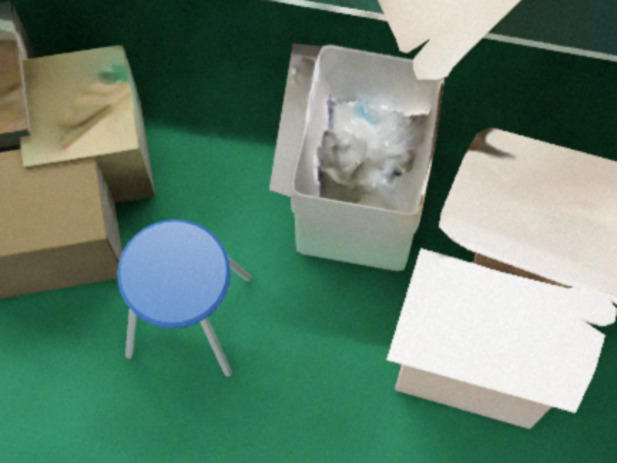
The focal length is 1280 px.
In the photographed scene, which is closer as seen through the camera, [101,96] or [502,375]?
[502,375]

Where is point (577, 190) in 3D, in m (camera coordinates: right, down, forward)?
(0.742, -0.114, 3.496)

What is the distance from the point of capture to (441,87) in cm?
351.7

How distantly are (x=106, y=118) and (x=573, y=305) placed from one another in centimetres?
139.8

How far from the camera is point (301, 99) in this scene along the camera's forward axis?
3512 mm

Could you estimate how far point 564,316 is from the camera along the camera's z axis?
11.096 ft

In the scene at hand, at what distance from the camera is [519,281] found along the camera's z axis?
134.39 inches

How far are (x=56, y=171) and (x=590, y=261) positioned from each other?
58.91 inches

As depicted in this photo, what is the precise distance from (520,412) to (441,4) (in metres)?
1.177

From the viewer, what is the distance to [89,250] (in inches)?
141.83

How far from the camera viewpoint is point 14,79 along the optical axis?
11.871ft

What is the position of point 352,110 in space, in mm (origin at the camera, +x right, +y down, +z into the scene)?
(128, -348, 3684)

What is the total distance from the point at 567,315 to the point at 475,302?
0.821 feet

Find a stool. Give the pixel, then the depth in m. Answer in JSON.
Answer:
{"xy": [185, 277], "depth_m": 3.410}

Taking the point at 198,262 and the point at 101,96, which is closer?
the point at 198,262

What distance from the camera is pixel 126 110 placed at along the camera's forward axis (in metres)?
3.640

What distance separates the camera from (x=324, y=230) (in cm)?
365.9

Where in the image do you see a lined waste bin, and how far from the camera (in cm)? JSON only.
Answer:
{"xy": [364, 153], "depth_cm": 367.1}
